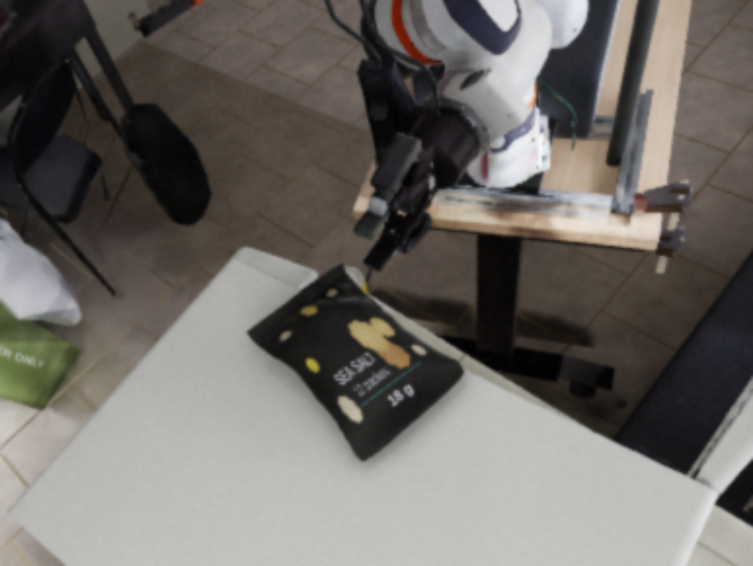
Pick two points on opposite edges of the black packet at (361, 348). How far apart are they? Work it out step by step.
True size ~ 10.9 cm
Edge pixels: (312, 393), (395, 318)
Size in pixels = sqrt((395 - 312)**2 + (393 - 318)**2) = 112 px
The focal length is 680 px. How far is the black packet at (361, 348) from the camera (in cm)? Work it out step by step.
Depth = focal length * true size / size in pixels = 680 * 10.9 / 112 = 66.2 cm
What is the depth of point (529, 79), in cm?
75.4
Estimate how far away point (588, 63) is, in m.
1.323
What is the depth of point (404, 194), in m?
0.687
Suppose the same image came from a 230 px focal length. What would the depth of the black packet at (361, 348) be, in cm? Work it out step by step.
Depth = focal length * true size / size in pixels = 230 * 10.9 / 112 = 22.4 cm
